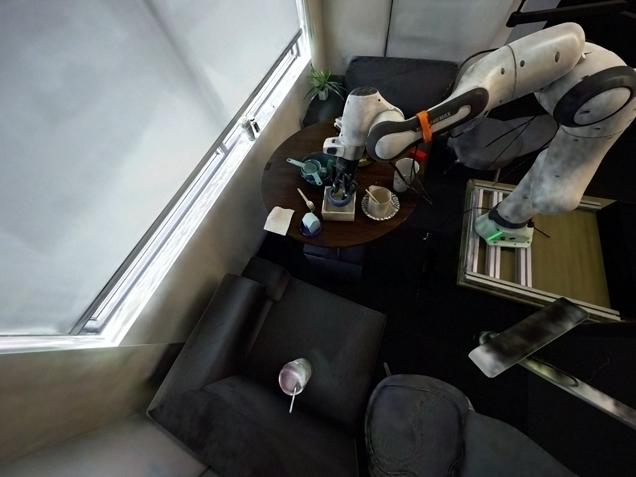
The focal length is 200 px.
Comparing the cream mug @ [374, 208] and the napkin @ [273, 222], the smaller distance from the camera belongs to the cream mug.
The camera's distance to the small green plant @ [324, 95] comes out to 1.92 metres.
A straight line from the napkin @ [273, 222] to the small green plant @ [324, 95] would be 1.65 metres long.
Straight-line distance, pixel [349, 30] to the cream mug @ [374, 208]: 2.02 metres.
The depth of pixel [422, 247] is 1.80 metres.
The scene depth at pixel [494, 323] is 1.50 metres.
Measured from the camera, pixel [362, 333] is 1.31 metres away.
